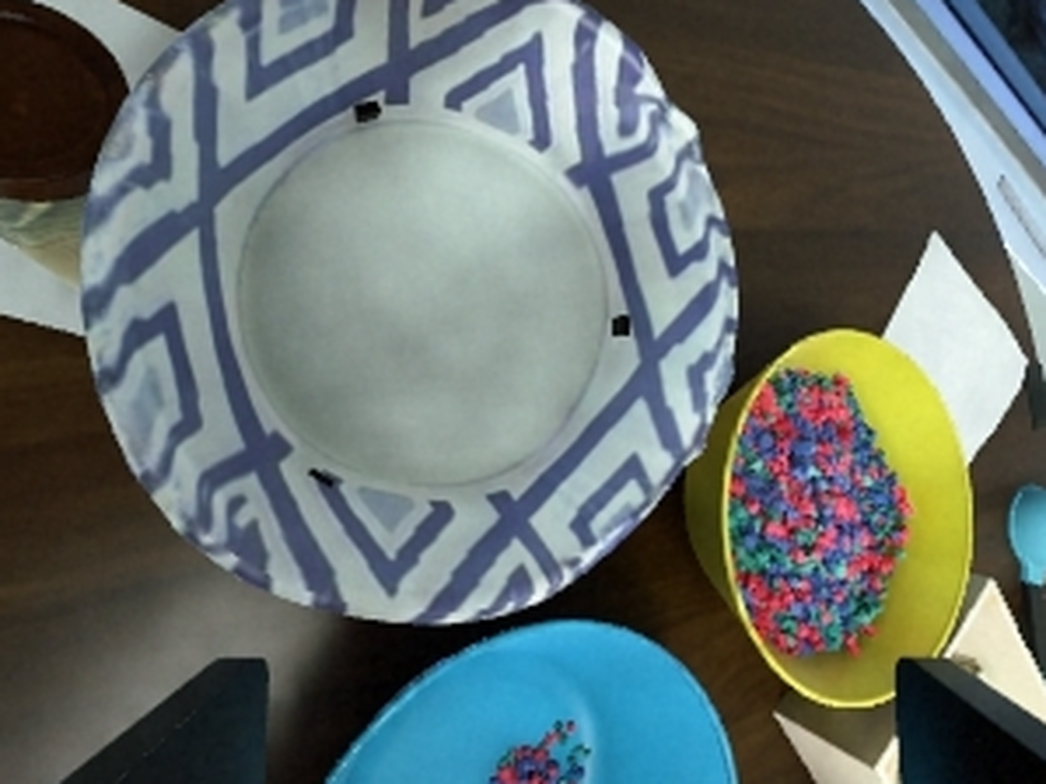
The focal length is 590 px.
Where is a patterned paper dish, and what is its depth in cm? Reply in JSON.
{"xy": [481, 365], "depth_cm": 17.2}
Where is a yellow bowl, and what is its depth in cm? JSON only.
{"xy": [932, 600], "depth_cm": 31.5}
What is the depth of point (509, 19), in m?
0.146
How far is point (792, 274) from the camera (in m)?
0.376
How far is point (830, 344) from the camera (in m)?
0.300
